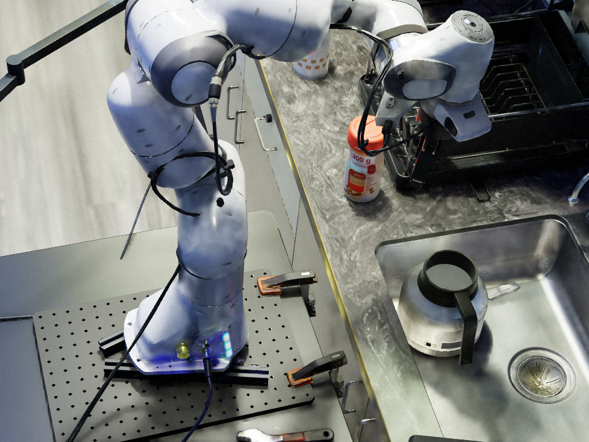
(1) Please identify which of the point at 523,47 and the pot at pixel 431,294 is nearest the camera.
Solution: the pot at pixel 431,294
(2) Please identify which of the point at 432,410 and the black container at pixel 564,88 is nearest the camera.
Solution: the point at 432,410
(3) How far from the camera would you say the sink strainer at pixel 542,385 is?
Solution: 2.34 meters
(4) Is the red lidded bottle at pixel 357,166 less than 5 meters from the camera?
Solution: yes
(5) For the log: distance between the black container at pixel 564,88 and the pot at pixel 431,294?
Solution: 0.52 meters
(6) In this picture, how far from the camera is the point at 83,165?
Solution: 3.58 meters
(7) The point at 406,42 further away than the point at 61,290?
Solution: no
